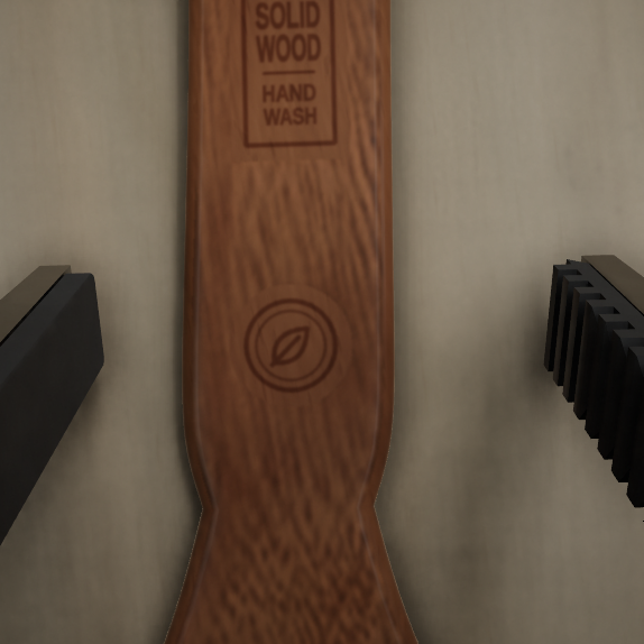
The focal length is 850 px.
to reach the spot at 369,139 the gripper should move how much each direction in its frame
No need to be exact. Right by 1 centimeter; up by 2 centimeters; forward by 1 centimeter
In the gripper's camera frame: up or down to point at the spot at 640,140? Up
Tell me the along-axis distance from the gripper's tips to the spot at 640,140. No need to be exact. Around 2 centimeters
Left/right offset of the spot at 640,140 with respect to the end effector? No need to be exact. Right by 4 centimeters
